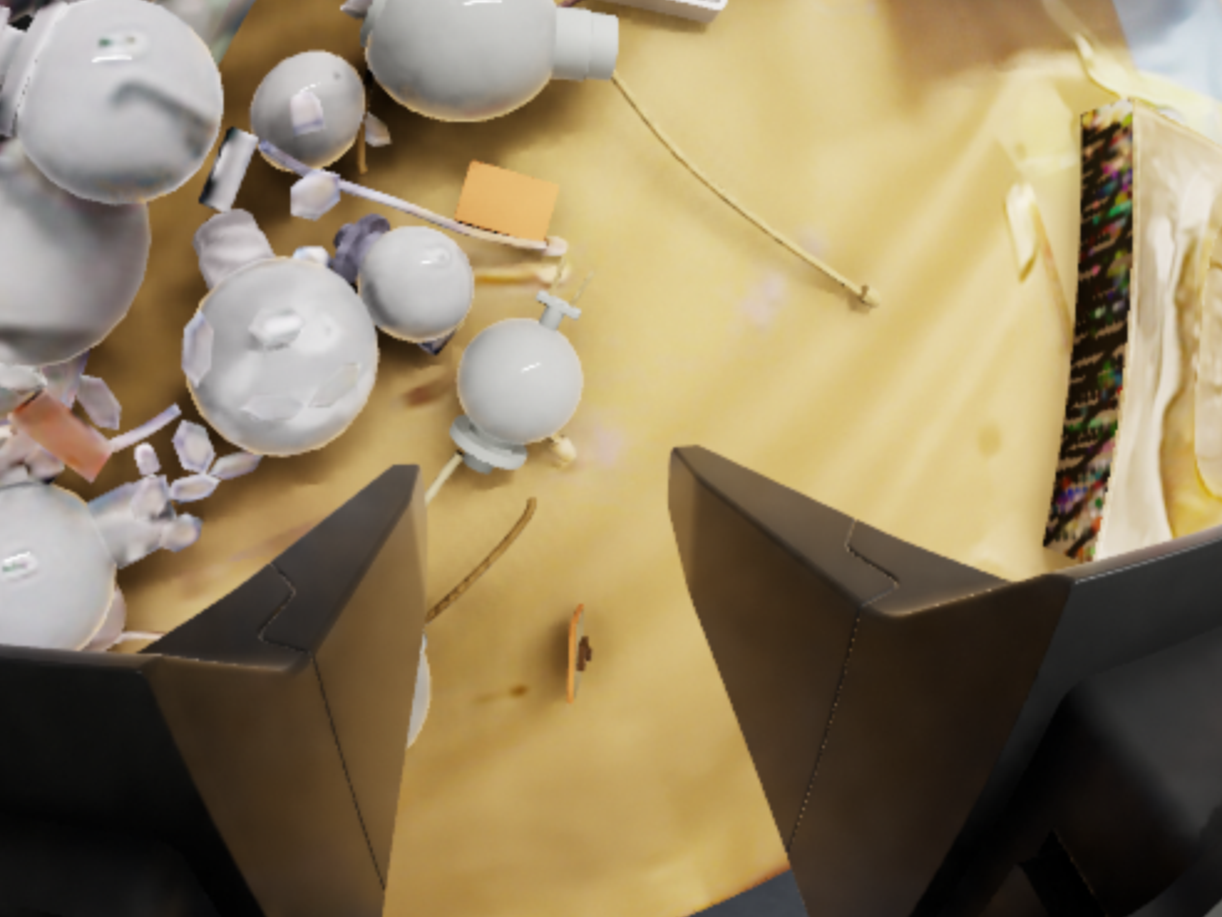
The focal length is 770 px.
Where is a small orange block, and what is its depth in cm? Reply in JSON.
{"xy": [497, 202], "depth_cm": 15.6}
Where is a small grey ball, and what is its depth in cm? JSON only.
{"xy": [517, 393], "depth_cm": 13.7}
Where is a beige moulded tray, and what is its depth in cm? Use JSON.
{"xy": [1188, 446], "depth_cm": 14.3}
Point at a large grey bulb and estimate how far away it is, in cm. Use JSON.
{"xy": [455, 53], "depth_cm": 12.6}
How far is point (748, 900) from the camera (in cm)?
22.2
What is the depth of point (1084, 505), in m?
0.16
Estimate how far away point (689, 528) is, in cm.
9.8
